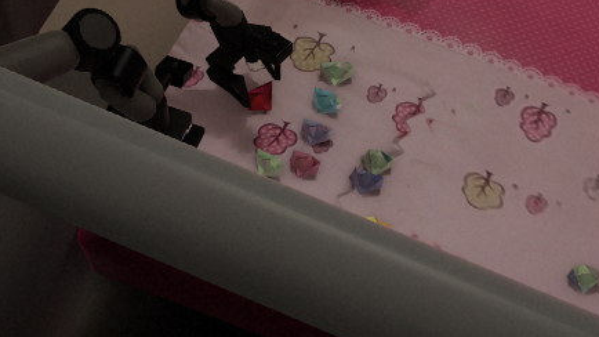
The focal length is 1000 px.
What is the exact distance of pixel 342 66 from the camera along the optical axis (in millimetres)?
1748

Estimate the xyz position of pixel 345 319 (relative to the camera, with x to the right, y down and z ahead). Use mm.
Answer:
(41, 133, 872)

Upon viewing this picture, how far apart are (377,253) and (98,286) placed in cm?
94.7

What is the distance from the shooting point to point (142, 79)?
1.31m

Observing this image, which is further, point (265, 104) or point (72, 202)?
point (265, 104)

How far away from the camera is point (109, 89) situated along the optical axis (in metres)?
1.27

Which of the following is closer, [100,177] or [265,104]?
[100,177]

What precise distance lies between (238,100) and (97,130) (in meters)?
0.73

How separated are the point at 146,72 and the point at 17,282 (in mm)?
347

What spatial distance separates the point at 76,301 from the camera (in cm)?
166.3

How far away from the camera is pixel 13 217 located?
4.243 ft

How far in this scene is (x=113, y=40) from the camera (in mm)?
1235

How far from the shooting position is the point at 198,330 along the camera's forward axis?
1.71m

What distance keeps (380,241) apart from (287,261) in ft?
0.28

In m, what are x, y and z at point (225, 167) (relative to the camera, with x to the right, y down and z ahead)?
(-0.067, 0.000, 0.922)

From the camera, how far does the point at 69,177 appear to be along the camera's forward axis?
35.88 inches
